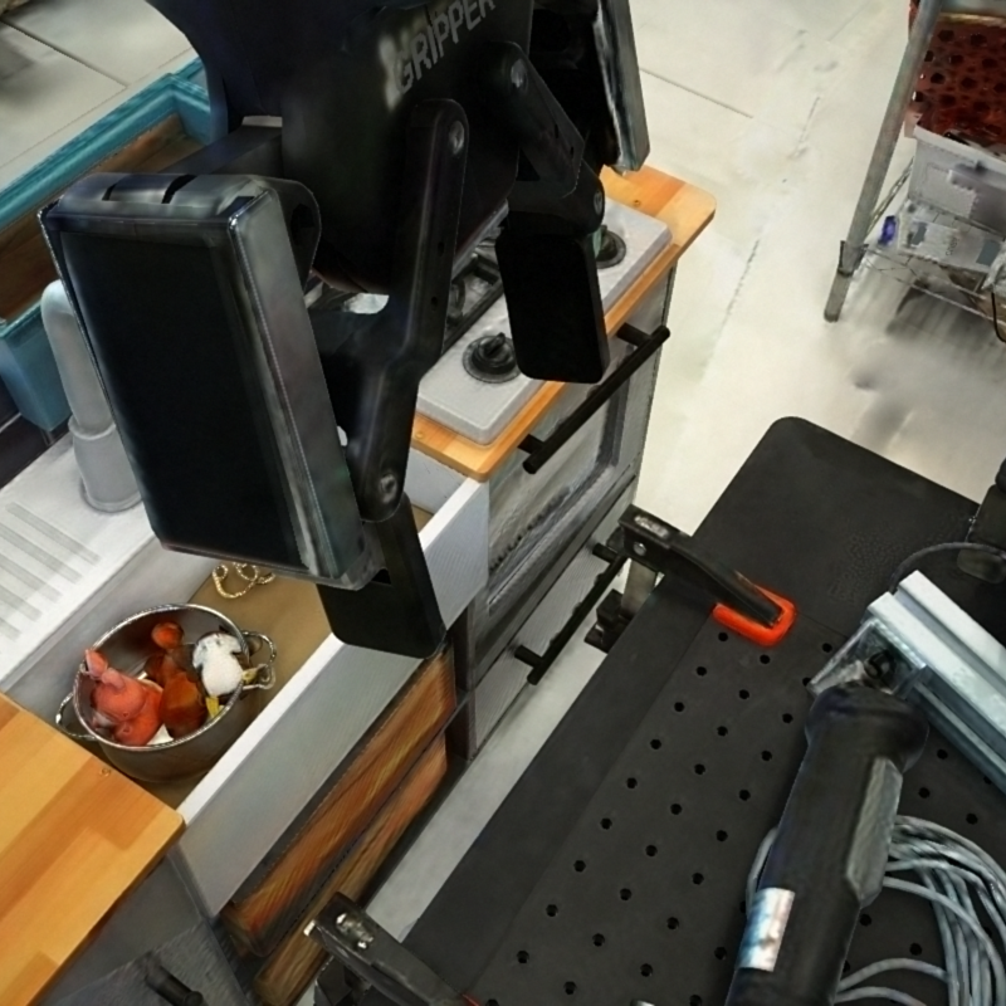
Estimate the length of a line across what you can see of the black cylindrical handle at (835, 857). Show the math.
Physical size ≈ 5.0 cm
Edges: (773, 839), (885, 872)
Apparent size = sqrt((885 - 773)^2 + (872 - 839)^2) = 117 px
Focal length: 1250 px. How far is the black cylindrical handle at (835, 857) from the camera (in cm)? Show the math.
Depth = focal length * physical size / apparent size = 1250 * 5.0 / 117 = 53.4 cm
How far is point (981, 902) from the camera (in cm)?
59.6
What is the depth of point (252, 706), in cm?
88.4
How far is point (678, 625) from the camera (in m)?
0.69
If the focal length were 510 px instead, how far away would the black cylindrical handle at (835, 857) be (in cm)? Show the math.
Depth = focal length * physical size / apparent size = 510 * 5.0 / 117 = 21.8 cm
